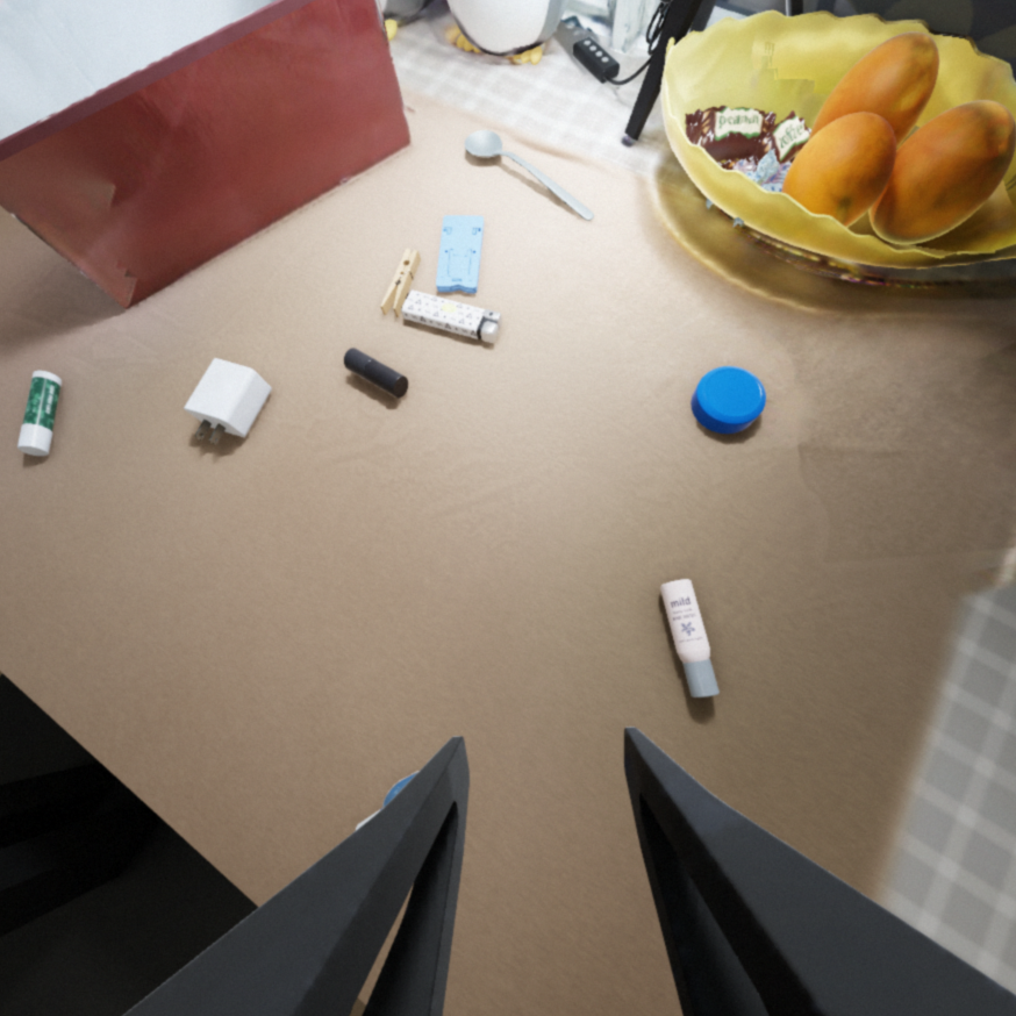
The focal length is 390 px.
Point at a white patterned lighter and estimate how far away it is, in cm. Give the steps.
Position in the image: (483, 324)
Edges: (403, 302), (499, 328)
Size in the image = √((499 − 403)² + (328 − 302)²) = 99 px
Actual size ≈ 8.4 cm
Depth = focal length × actual size ÷ size in the image = 390 × 8.4 ÷ 99 = 33.1 cm
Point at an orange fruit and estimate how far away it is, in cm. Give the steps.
Position in the image: (941, 193)
Edges: (909, 137), (979, 207)
Size in the image = √((979 − 909)² + (207 − 137)²) = 99 px
Actual size ≈ 7.2 cm
Depth = focal length × actual size ÷ size in the image = 390 × 7.2 ÷ 99 = 28.4 cm
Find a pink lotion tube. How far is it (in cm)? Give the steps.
Position in the image: (677, 600)
Edges: (675, 581), (696, 661)
Size in the image = √((696 − 675)² + (661 − 581)²) = 83 px
Actual size ≈ 5.0 cm
Depth = focal length × actual size ÷ size in the image = 390 × 5.0 ÷ 83 = 23.5 cm
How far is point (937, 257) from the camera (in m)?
0.283
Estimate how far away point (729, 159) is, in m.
0.335
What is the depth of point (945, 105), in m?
0.316
